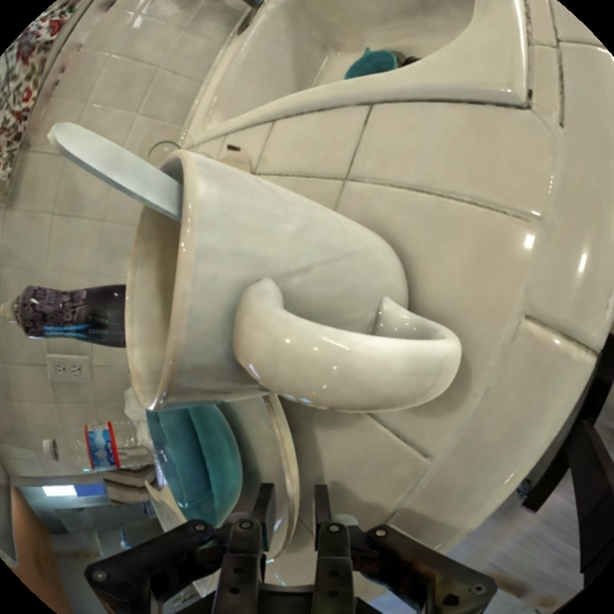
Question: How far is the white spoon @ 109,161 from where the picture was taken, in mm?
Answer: About 36 millimetres from the camera.

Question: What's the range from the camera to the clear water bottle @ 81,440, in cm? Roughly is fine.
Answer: The depth is 22 centimetres.

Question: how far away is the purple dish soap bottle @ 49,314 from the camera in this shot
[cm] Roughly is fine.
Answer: I'd estimate 20 centimetres.

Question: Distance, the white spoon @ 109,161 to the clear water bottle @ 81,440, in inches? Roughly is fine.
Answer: Straight line: 14 inches.

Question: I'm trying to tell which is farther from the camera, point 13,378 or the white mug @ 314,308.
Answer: I'd go with point 13,378.

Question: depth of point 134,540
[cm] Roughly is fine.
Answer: Roughly 102 centimetres.

